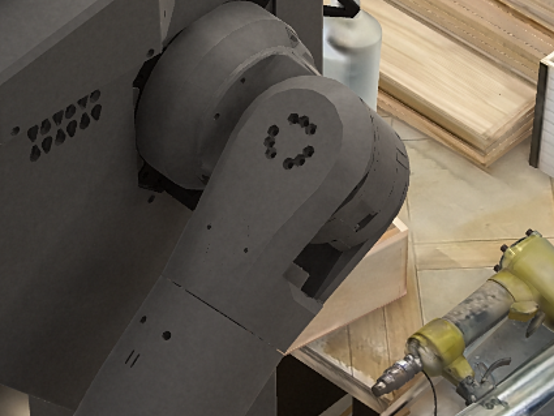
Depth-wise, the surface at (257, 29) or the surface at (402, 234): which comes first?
The surface at (257, 29).
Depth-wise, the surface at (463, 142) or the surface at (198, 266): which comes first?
The surface at (198, 266).
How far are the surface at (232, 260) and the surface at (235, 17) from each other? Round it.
0.2m.
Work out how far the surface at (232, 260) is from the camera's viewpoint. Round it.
2.1m.
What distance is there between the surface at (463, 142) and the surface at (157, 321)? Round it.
1.0m.
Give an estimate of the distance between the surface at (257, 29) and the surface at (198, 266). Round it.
0.2m.
